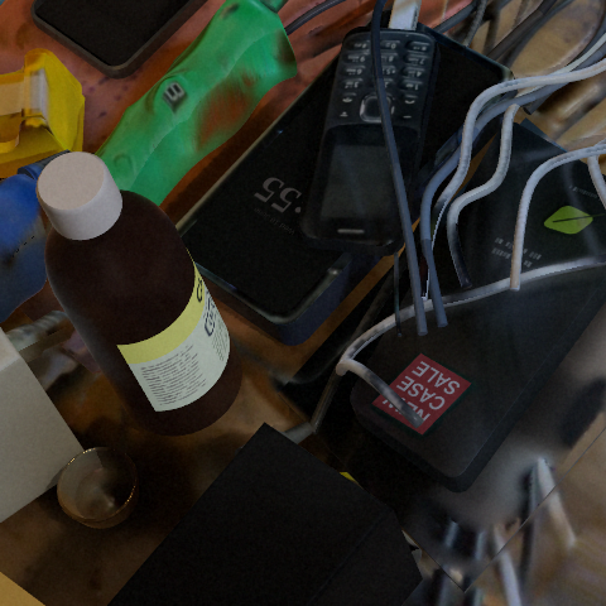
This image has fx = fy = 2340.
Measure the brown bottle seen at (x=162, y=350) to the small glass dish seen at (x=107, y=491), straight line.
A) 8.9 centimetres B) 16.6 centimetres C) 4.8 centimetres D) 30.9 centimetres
A
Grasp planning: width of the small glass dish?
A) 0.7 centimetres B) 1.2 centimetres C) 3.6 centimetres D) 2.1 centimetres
C
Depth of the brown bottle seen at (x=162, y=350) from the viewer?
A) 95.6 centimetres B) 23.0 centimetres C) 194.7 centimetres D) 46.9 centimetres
A
